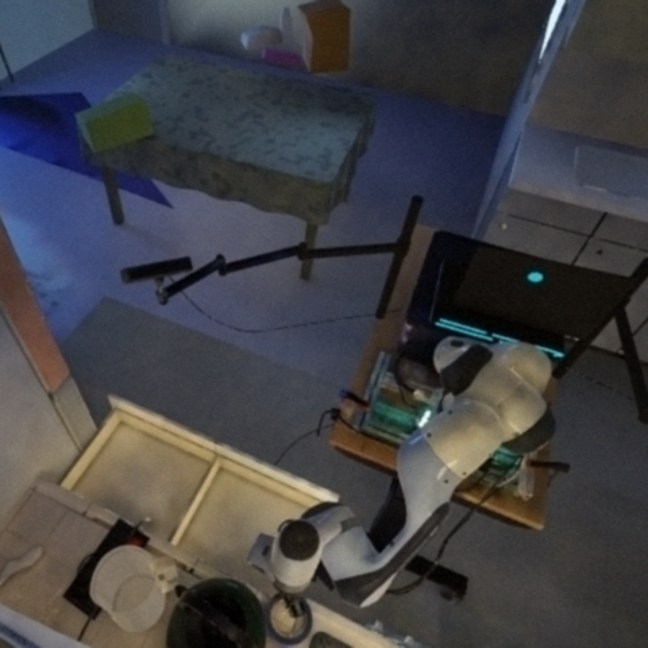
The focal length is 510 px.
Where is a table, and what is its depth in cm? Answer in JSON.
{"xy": [299, 177], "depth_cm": 261.0}
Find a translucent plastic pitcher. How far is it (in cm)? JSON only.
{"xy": [124, 590], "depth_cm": 119.2}
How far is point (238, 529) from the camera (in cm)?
146.1
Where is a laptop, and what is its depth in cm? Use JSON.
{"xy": [508, 308], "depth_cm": 149.0}
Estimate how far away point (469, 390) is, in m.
0.901
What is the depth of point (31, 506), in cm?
131.9
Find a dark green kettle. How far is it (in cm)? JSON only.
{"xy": [253, 612], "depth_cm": 109.0}
